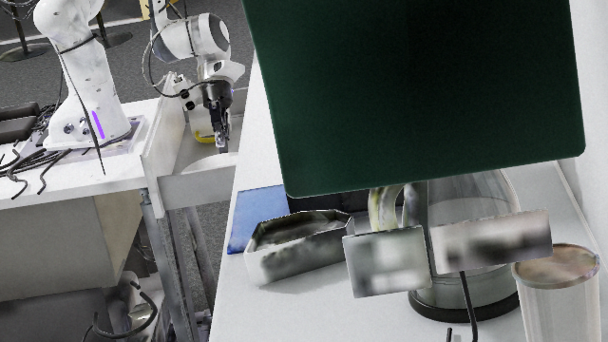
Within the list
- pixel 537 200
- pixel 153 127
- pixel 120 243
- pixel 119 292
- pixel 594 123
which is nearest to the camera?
pixel 594 123

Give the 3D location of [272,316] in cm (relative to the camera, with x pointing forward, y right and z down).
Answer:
(177.6, -4.6, 21.3)

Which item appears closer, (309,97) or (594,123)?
(309,97)

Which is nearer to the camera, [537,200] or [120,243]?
[537,200]

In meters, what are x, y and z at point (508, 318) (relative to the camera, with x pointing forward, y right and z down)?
(1.649, 0.277, 0.200)

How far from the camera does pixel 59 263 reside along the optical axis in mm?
2955

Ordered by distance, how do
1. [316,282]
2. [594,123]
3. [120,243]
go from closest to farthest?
[594,123], [316,282], [120,243]

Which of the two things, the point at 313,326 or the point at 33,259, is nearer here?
the point at 313,326

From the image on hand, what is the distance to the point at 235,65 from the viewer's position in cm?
294.3

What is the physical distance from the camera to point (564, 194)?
1.970 metres

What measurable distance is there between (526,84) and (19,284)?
194.4 centimetres

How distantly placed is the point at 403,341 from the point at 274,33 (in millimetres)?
539

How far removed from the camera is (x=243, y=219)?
6.882ft

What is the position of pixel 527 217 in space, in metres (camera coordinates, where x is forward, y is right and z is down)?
(1.376, 0.253, 0.052)

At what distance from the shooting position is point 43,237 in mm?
2929

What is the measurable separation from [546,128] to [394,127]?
0.167m

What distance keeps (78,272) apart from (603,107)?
1730 millimetres

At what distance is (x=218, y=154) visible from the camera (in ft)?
9.611

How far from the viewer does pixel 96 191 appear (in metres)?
2.813

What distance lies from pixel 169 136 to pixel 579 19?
5.041ft

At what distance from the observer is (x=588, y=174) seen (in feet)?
5.761

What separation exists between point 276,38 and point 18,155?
1854mm

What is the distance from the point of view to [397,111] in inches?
52.37
